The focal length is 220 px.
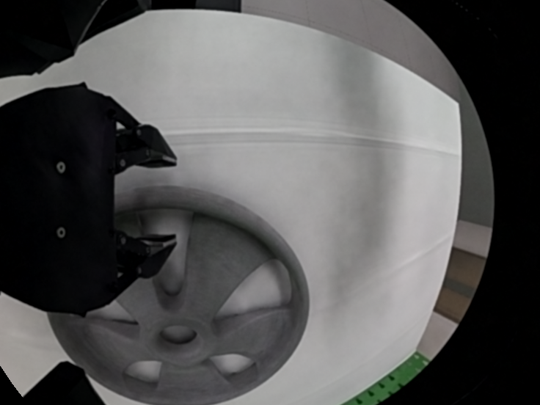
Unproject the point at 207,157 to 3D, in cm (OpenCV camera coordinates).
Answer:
(-5.9, -4.2, 19.6)

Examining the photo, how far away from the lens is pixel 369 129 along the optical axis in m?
0.269

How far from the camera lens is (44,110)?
1.15 inches

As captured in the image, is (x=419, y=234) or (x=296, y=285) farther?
(x=419, y=234)

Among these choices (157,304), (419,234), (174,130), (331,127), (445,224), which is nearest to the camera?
(157,304)

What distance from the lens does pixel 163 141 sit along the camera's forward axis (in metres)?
0.127

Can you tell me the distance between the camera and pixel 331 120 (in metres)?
0.243

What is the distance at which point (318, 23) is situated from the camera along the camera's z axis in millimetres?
1083

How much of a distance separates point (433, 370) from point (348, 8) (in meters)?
2.007

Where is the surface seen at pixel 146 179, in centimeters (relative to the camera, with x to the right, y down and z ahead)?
(-11.4, -2.1, 17.7)

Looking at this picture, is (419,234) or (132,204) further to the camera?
(419,234)

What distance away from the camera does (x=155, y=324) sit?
154 millimetres

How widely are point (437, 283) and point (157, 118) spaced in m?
0.761

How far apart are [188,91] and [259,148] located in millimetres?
92

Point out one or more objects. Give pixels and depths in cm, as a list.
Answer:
- gray spoked wheel (105, 345): 16.0 cm

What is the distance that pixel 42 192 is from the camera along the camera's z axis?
32 millimetres

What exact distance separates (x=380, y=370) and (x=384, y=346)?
0.158m

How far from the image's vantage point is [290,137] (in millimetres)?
226
